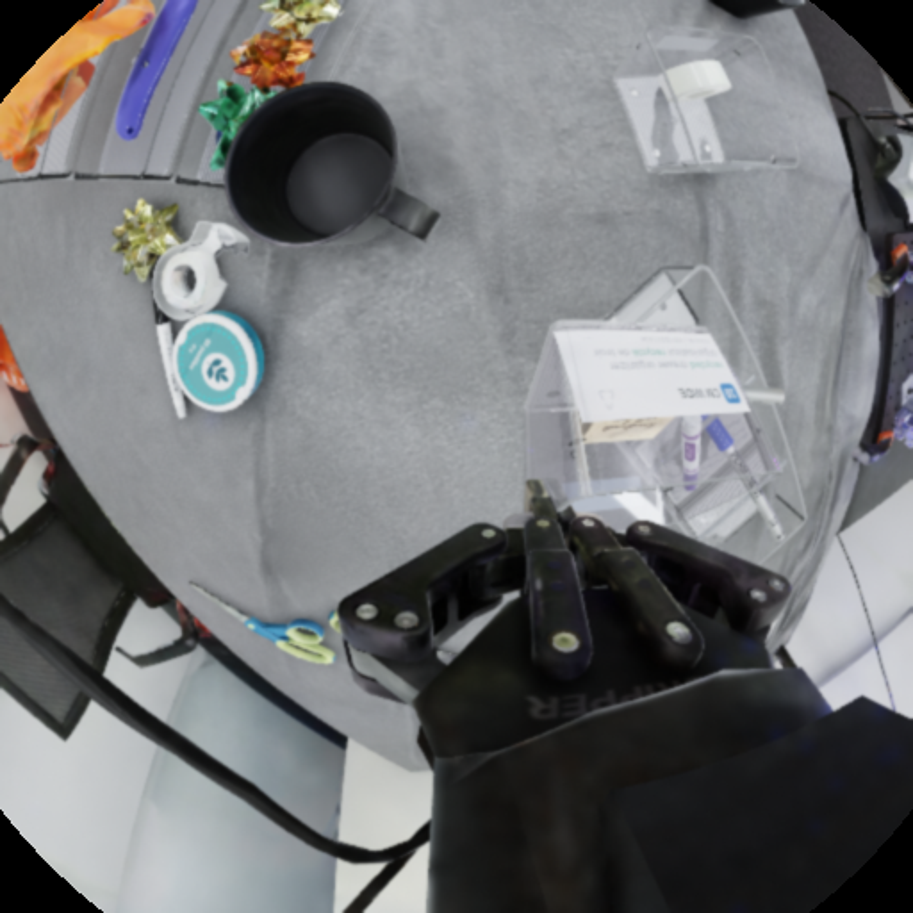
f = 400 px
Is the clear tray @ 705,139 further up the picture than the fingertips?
Yes

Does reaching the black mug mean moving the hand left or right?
left

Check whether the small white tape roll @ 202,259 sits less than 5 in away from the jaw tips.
No

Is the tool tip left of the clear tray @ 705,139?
Yes

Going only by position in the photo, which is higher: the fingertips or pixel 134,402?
Pixel 134,402

